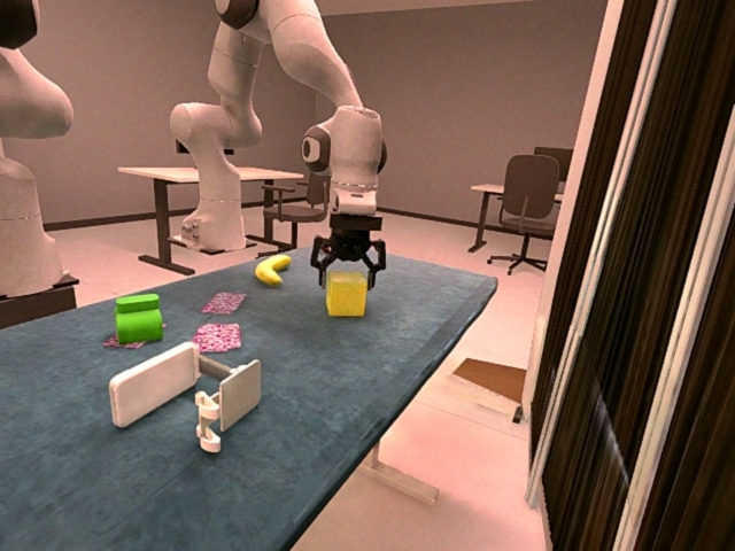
The distance separating the green toy block at 133,319 and the yellow cube at 354,284 is roughly 14.6in.
The z-distance from the camera to the yellow cube at 354,284 is 30.6in.
The additional distance from the camera to the flat brown panel at 493,373, beyond the white phone stand at 176,377, is 62.0in.
The vector from the flat brown panel at 493,373 to the white phone stand at 176,377 has a length of 72.6in.
The camera's distance to the yellow banana at 280,262 is greater than its distance to the green toy block at 133,319 by 15.4in.
